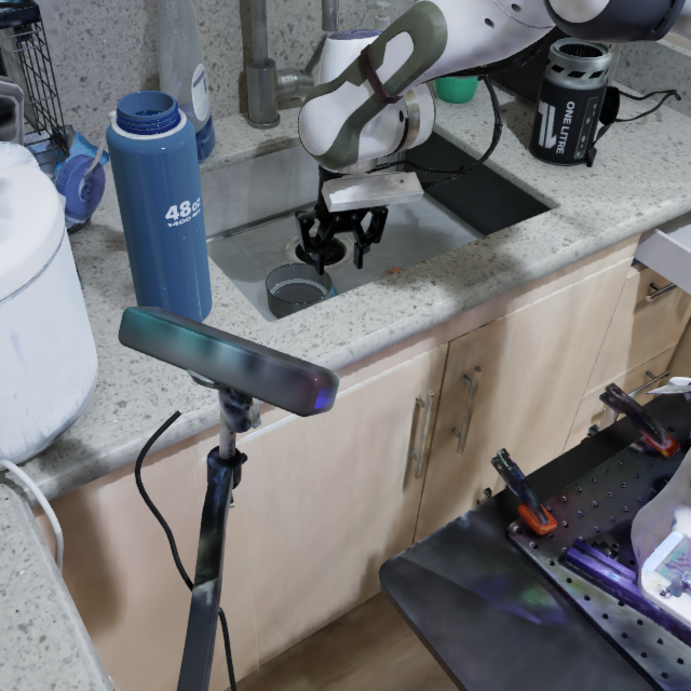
Question: Check whether the distance from the camera to the cabinet door at 334,485 is below 60 centimetres. Return a boolean.
Answer: False

Question: Camera-to-dish rack at 10,9 range? A rough figure will do. Tell me briefly.
Answer: 87 centimetres, roughly.

Question: Are the camera and the blue water bottle at 176,240 less than 42 centimetres apart? Return a boolean.
Answer: False

Question: Tell me the distance from the viewpoint to the spot at pixel 527,270. A rough figure will do. Tell me briefly.
Answer: 108 centimetres.

Question: does the spot at pixel 500,650 exceed 100 centimetres in distance from the camera
Return a boolean.
Answer: False

Question: how far away is the spot at pixel 217,524 from the camera in this shot
A rough figure will do. Tell me briefly.
Answer: Its depth is about 56 centimetres.

Question: Farther one, the spot at pixel 398,148 or the spot at pixel 213,66? Tell me briefly.
Answer: Looks like the spot at pixel 213,66.

